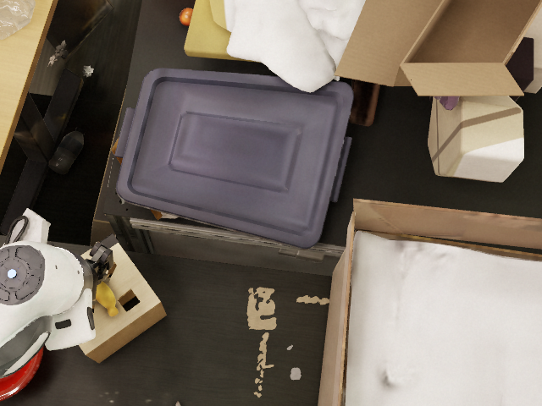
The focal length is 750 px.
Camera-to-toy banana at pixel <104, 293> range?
117.4 cm.
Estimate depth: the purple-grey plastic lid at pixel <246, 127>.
128.4 cm.
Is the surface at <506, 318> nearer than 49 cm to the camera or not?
Nope.
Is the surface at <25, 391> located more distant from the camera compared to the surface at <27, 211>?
Yep.
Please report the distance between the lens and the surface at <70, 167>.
216.9 cm.
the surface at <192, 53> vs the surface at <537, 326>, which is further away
The surface at <192, 53>.
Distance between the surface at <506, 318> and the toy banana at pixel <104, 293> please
61.1 cm.
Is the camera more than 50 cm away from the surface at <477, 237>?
Yep.
